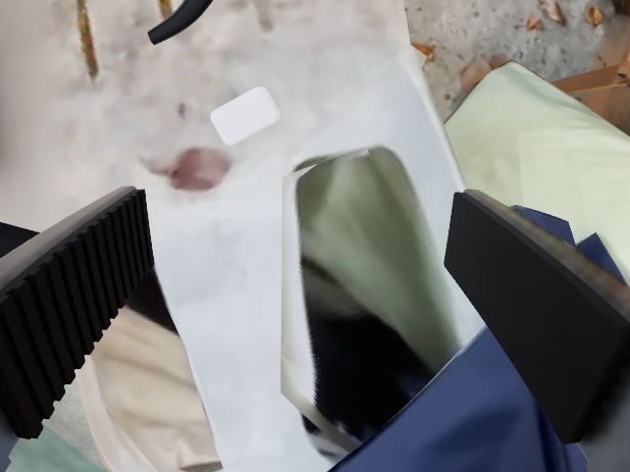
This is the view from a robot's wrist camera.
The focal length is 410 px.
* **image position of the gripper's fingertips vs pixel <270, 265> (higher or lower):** higher
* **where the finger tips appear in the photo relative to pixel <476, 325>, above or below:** above
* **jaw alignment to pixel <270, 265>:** left: 1.8 centimetres / down: 7.5 centimetres
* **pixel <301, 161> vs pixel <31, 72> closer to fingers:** pixel <301, 161>
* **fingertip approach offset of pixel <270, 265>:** 13.1 centimetres
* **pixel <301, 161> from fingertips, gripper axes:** right: 0.1 centimetres / down: 1.3 centimetres / forward: 15.8 centimetres
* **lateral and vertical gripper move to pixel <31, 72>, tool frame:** left: 20.2 centimetres / up: 7.0 centimetres
